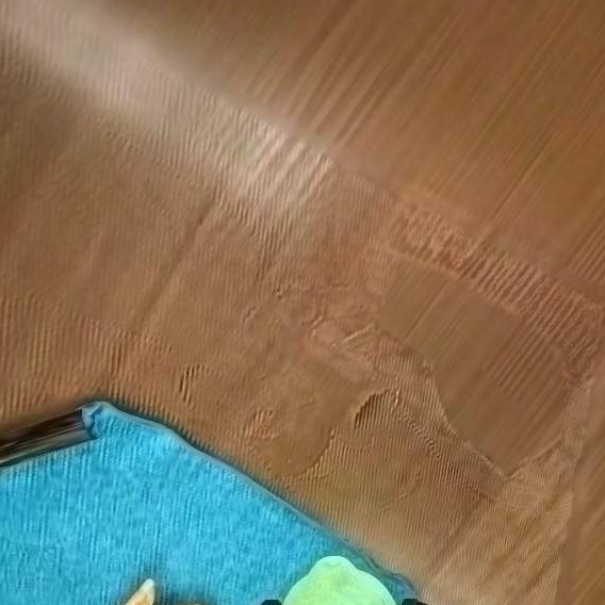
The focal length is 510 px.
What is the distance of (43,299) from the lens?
0.804 feet

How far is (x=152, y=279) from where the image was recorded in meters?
0.239

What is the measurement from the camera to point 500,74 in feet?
0.734

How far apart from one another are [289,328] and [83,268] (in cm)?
9.6

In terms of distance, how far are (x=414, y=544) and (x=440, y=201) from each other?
155 millimetres

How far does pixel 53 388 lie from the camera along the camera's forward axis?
24.3cm

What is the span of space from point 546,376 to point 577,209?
0.242ft

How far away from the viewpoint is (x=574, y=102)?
219 mm

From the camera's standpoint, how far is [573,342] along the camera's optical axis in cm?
21.4

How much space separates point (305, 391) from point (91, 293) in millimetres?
105

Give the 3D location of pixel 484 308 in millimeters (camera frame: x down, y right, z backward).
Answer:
(3, 81, -220)

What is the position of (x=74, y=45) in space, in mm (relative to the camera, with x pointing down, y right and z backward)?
(-108, -96, -248)

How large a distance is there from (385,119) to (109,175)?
0.404ft

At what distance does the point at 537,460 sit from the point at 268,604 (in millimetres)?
132

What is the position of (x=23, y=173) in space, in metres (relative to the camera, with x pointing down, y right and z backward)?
(-0.054, -0.120, -0.249)

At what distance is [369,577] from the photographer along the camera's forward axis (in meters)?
0.157

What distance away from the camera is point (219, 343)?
234 mm

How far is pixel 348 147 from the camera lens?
23.1cm
